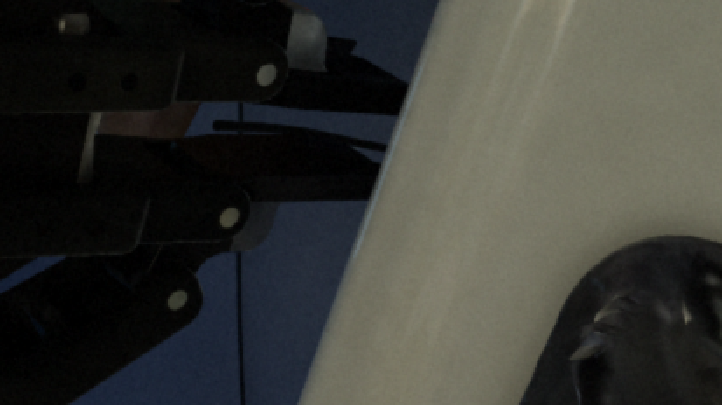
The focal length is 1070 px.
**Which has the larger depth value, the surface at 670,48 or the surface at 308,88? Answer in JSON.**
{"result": "surface at 308,88"}

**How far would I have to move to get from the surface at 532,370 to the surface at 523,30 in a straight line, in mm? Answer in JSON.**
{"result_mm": 59}

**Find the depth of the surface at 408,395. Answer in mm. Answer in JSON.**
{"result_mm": 204}

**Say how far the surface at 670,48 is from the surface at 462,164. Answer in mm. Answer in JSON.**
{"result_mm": 42}

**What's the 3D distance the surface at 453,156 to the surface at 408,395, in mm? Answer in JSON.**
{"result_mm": 48}

